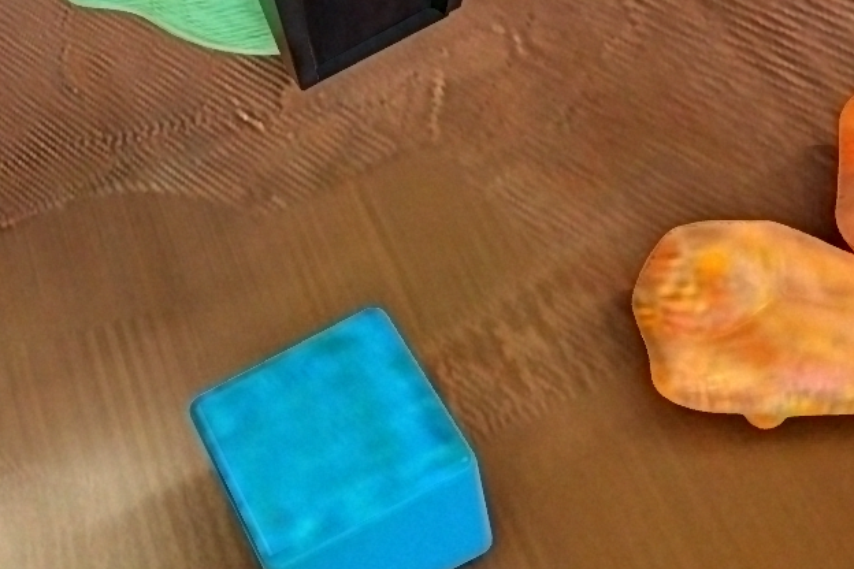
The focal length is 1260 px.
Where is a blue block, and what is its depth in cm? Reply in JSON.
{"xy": [315, 443], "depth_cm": 16.2}
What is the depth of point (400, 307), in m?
0.204
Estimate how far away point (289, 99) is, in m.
0.231
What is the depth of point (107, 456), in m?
0.204
